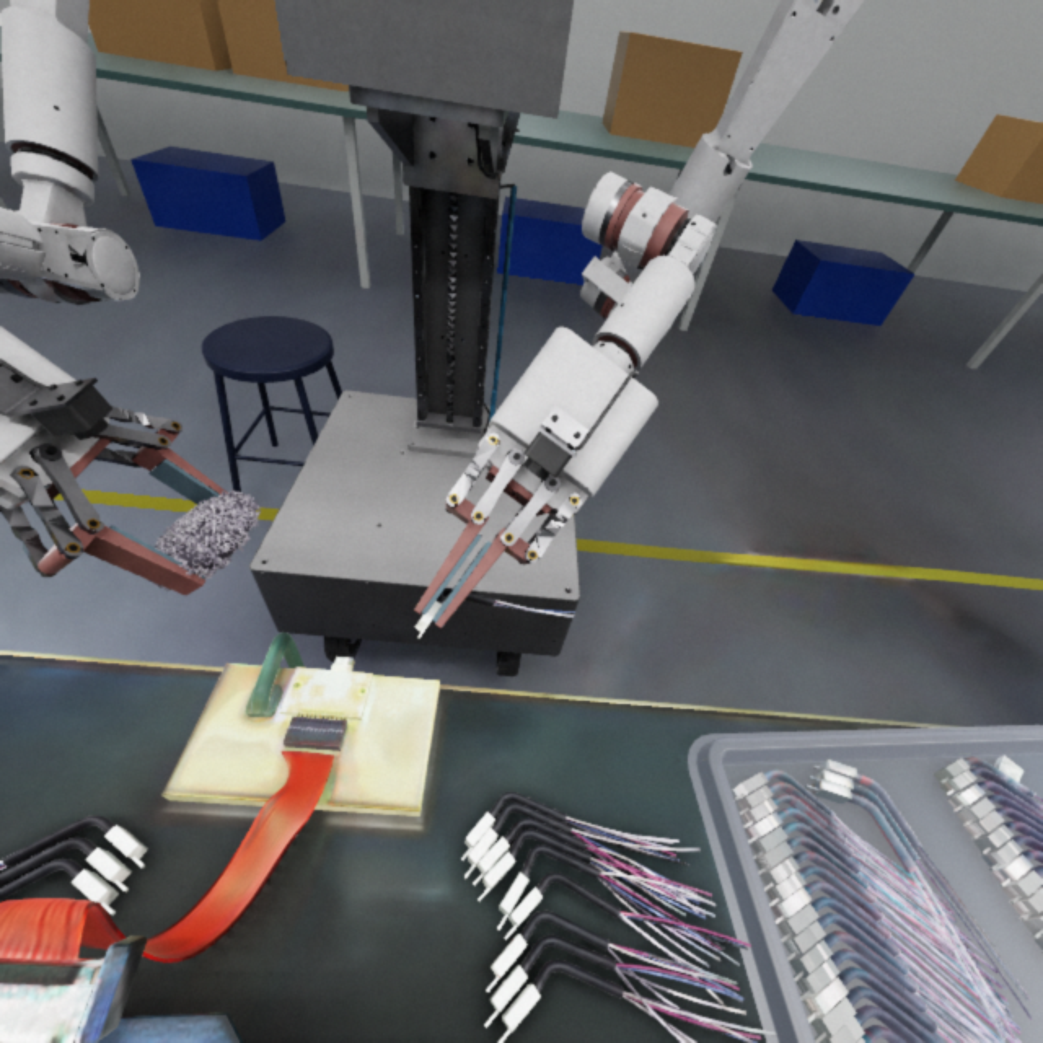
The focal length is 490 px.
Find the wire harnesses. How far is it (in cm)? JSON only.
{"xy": [905, 996], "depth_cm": 24.4}
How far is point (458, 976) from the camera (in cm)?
23.6
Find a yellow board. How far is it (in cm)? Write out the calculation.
Location: (362, 761)
Edges: (194, 731), (429, 750)
Size in pixels = √((429 - 194)² + (750 - 731)²) = 236 px
Real size ≈ 13.9 cm
Depth = focal length × real size / size in pixels = 490 × 13.9 / 236 = 28.9 cm
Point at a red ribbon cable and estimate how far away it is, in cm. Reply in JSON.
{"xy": [308, 789], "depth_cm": 26.3}
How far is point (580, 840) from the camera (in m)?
0.28
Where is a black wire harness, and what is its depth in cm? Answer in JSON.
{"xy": [116, 833], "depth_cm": 24.9}
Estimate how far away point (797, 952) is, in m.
0.25
